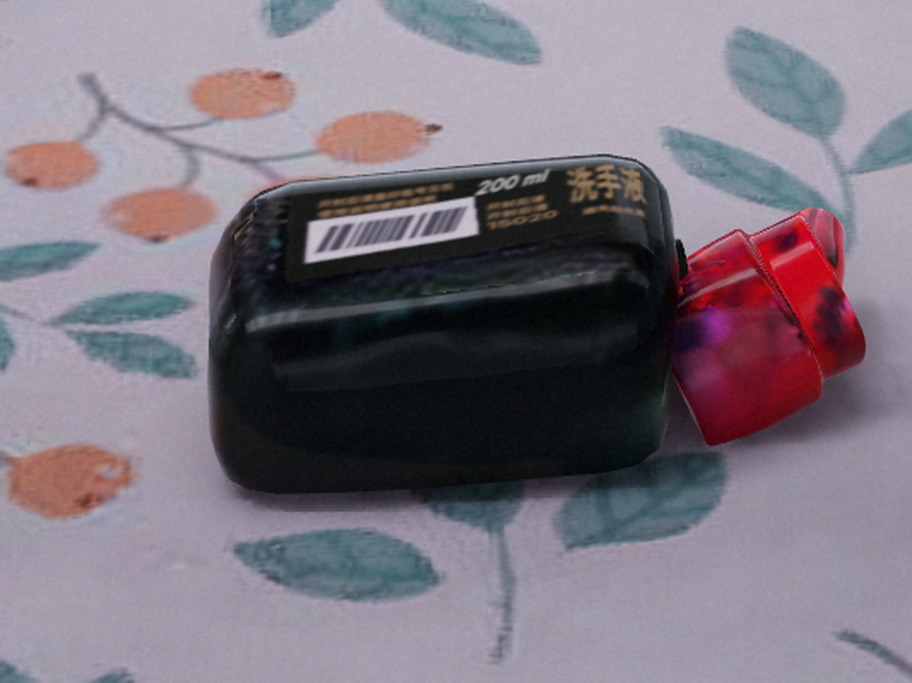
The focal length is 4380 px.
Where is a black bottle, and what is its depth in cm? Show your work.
Location: (375, 375)
Opposite edges: (208, 347), (677, 307)
Apparent span = sqrt((677 - 208)^2 + (347 - 307)^2) = 471 px
Physical span ≈ 7.7 cm
Depth = focal length * physical span / apparent span = 4380 * 7.7 / 471 = 71.6 cm
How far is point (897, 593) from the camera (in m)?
0.701
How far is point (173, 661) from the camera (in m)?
0.692
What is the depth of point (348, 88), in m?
0.851
